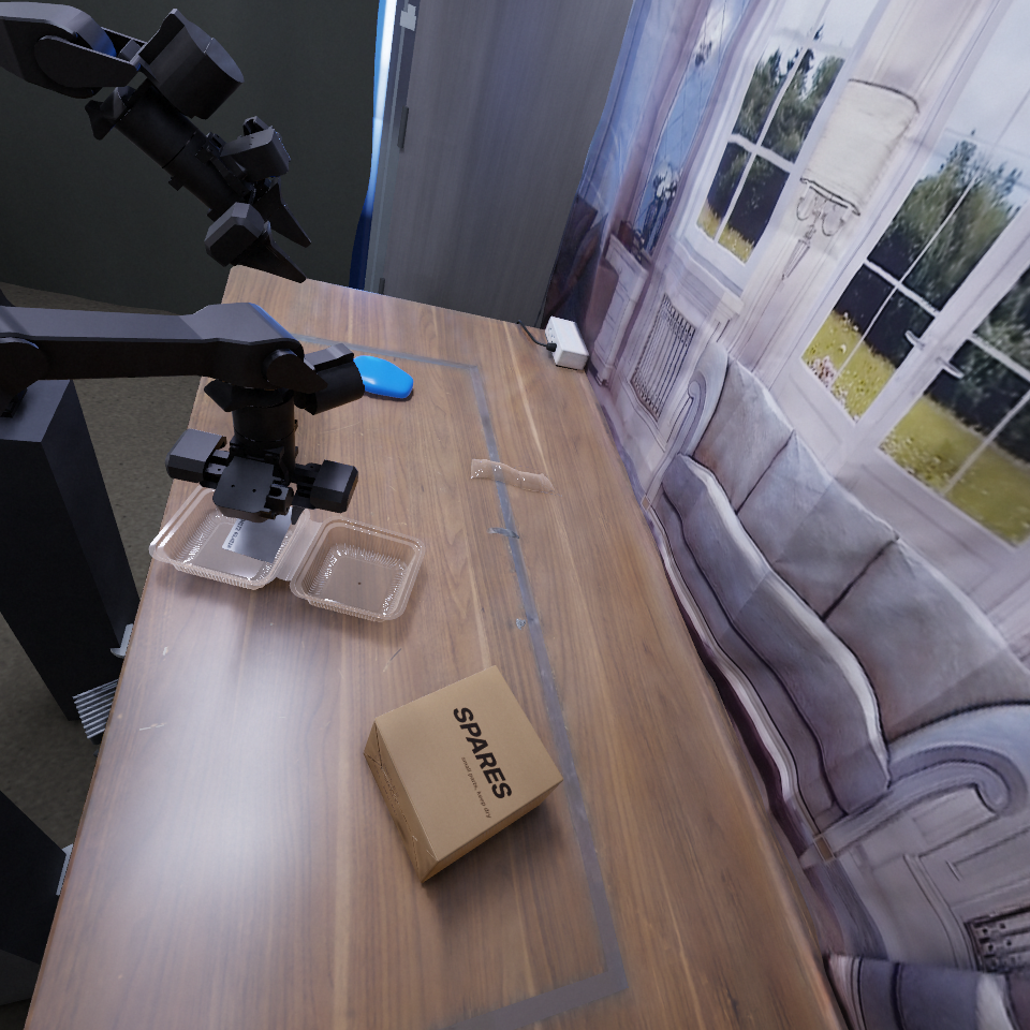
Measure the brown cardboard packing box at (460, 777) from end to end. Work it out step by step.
True size ≈ 15.8 cm
Edges: (415, 700), (494, 834)
Size in pixels = √((494 - 415)² + (834 - 700)²) = 156 px
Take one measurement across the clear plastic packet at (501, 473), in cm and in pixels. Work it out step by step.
True size ≈ 14.9 cm
Edges: (471, 467), (553, 484)
Size in pixels = √((553 - 471)² + (484 - 467)²) = 84 px
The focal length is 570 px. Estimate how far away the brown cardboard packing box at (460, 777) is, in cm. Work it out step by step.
Distance = focal length · true size / size in pixels = 570 · 15.8 / 156 = 57.7 cm
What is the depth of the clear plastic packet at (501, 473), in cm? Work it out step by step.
Distance = focal length · true size / size in pixels = 570 · 14.9 / 84 = 101.1 cm
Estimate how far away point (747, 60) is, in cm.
82.4
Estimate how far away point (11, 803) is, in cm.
70.8
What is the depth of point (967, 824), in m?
0.523
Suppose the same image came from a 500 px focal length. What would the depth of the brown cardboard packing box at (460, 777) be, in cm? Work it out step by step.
Distance = focal length · true size / size in pixels = 500 · 15.8 / 156 = 50.6 cm
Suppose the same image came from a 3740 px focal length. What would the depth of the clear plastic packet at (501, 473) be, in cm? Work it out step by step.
Distance = focal length · true size / size in pixels = 3740 · 14.9 / 84 = 663.4 cm
